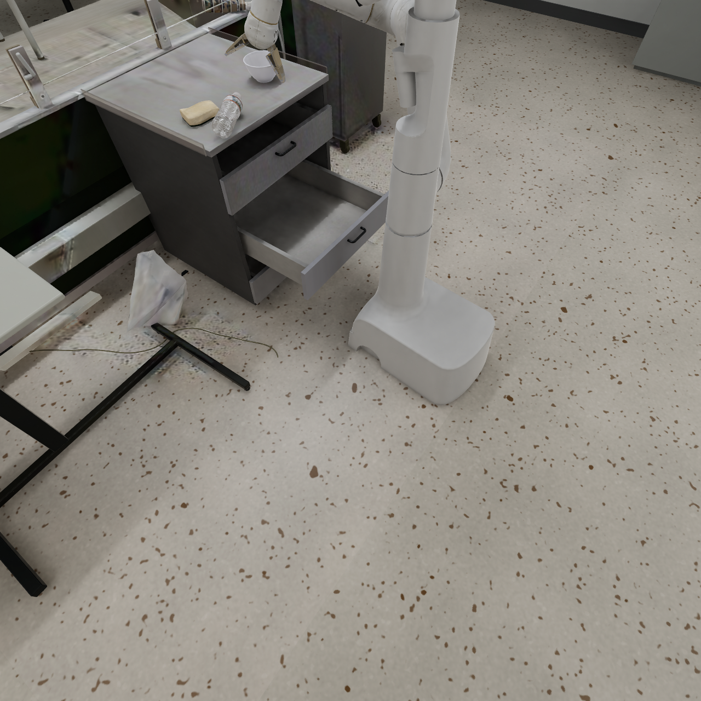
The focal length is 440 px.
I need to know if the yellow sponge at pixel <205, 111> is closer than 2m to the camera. Yes.
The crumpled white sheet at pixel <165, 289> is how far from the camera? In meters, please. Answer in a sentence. It's roughly 1.86m from the lens.
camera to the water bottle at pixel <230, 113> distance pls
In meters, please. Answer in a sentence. The water bottle at pixel <230, 113> sits about 1.39m away.
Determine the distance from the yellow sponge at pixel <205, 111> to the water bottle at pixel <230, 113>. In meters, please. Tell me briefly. Somewhere around 0.11m.
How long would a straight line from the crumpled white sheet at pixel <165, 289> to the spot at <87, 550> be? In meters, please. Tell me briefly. Somewhere around 1.00m.
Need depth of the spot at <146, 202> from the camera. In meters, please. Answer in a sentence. It's roughly 1.94m from the lens.
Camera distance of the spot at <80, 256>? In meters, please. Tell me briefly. Depth: 1.81m.
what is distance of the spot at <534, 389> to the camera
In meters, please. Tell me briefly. 1.80m or so.
